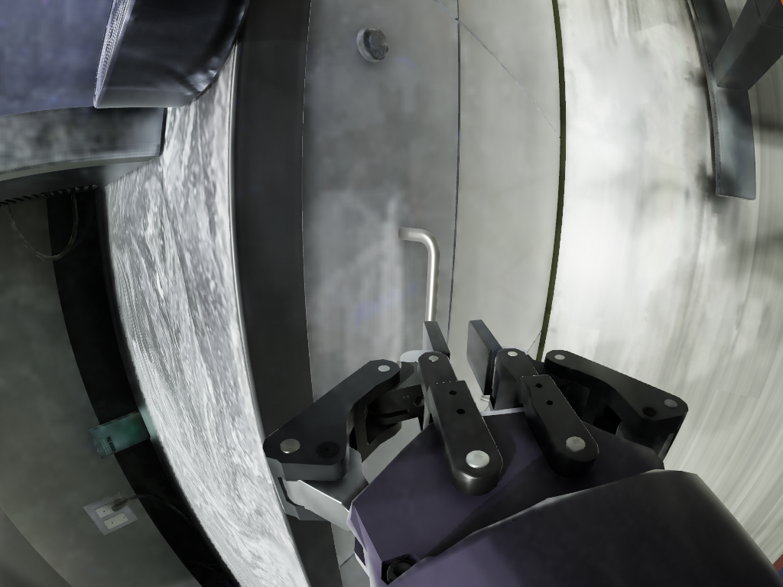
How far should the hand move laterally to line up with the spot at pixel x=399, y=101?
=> Left: 2.4 cm.
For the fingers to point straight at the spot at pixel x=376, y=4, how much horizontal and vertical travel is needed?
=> Left: 3.8 cm, then up: 19.5 cm.
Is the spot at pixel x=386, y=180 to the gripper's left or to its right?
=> Left.
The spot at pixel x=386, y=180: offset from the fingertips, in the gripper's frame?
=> Left: 3.2 cm, then up: 7.9 cm, then forward: 5.6 cm.
